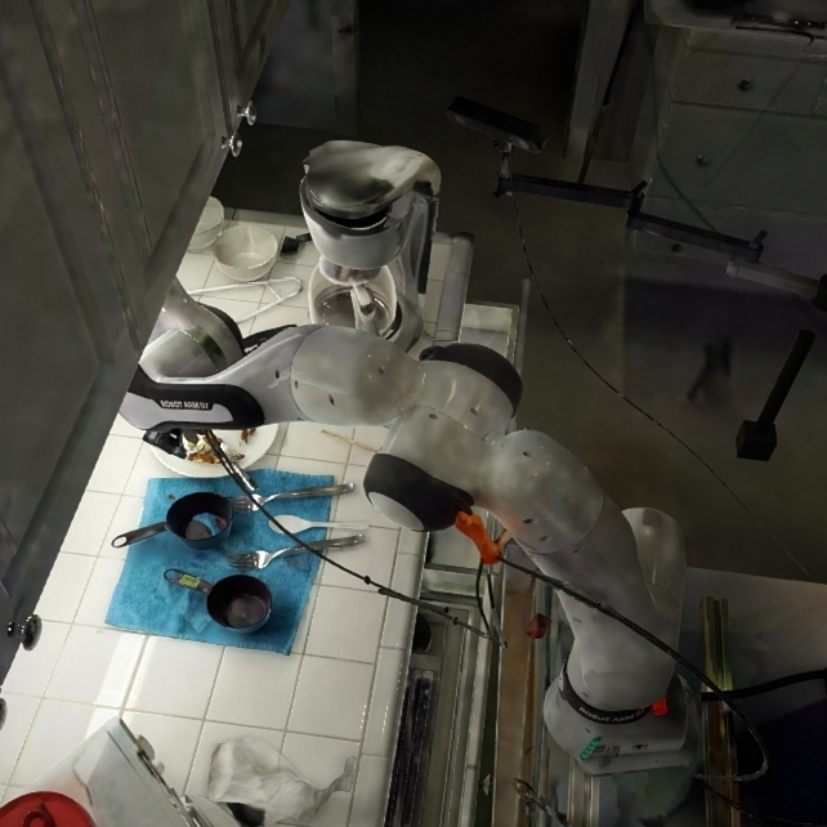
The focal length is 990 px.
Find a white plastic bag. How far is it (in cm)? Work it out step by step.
Pixel: (275, 787)
Edges: (208, 776), (328, 797)
Span in pixels = √((328 − 208)² + (797 − 776)²) = 122 px
True span ≈ 16.1 cm
Depth = focal length × true span ÷ span in pixels = 990 × 16.1 ÷ 122 = 130.6 cm
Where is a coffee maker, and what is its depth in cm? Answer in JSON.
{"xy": [392, 220], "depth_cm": 162.9}
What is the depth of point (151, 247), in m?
1.067
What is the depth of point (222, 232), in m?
1.835
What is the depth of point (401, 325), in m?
1.710
